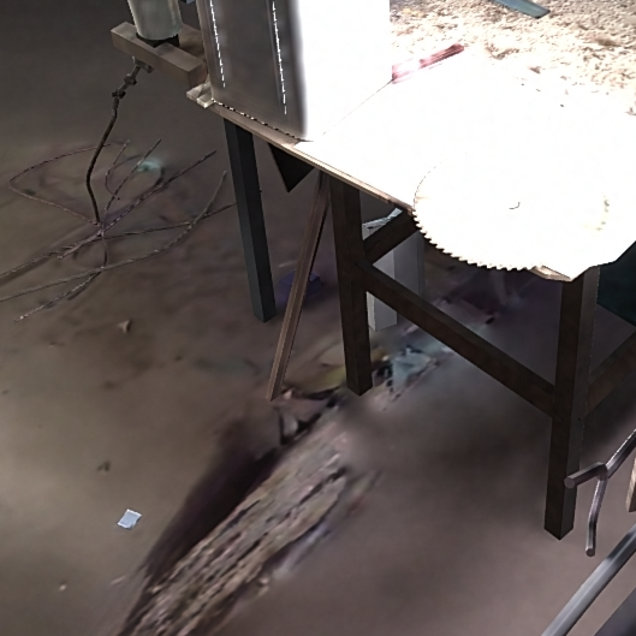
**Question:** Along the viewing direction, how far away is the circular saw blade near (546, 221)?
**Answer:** approximately 1.94 m

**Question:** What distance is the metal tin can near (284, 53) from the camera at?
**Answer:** approximately 2.02 m

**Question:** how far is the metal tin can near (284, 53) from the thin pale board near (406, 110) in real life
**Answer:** approximately 0.27 m

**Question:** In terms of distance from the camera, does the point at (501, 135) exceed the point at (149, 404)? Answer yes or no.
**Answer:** no

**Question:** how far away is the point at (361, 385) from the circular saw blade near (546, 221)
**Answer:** approximately 1.11 m

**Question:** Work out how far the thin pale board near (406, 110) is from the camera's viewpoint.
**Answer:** approximately 2.18 m

